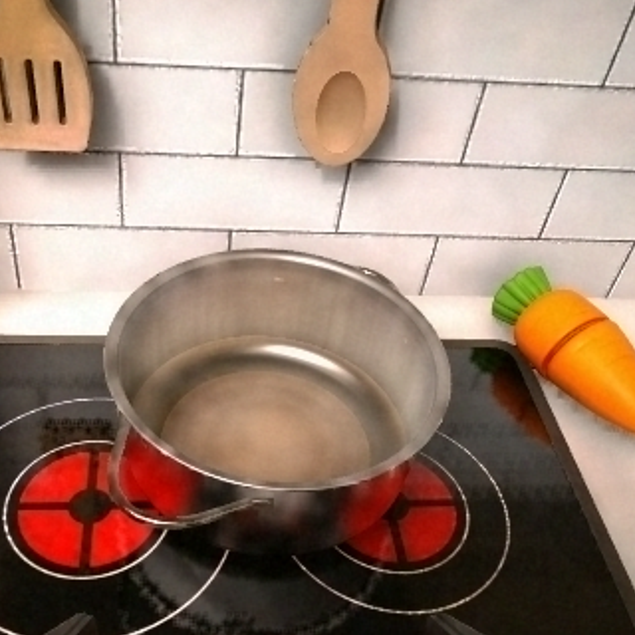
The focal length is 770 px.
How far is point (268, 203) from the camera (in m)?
0.344
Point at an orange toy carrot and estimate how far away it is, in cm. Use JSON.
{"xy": [622, 399], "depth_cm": 31.1}
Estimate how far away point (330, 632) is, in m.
0.253
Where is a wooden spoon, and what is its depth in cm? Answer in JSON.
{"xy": [358, 92], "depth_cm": 28.6}
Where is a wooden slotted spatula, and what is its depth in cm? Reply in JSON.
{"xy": [44, 38], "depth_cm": 26.4}
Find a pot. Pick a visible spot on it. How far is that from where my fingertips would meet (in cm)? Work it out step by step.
Where the fingertips would meet: pixel (261, 632), depth ≈ 12.6 cm
Pot: pixel (312, 364), depth ≈ 33.8 cm
Forward = object depth − fingertip depth = 33.8 − 12.6 = 21.2 cm
Right of the fingertips ≈ 2.7 cm
Down from the fingertips ≈ -4.8 cm
Straight-line distance = √(forward² + right² + down²) = √(21.2² + 2.7² + (-4.8)²) = 21.9 cm
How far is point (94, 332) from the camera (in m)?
0.352
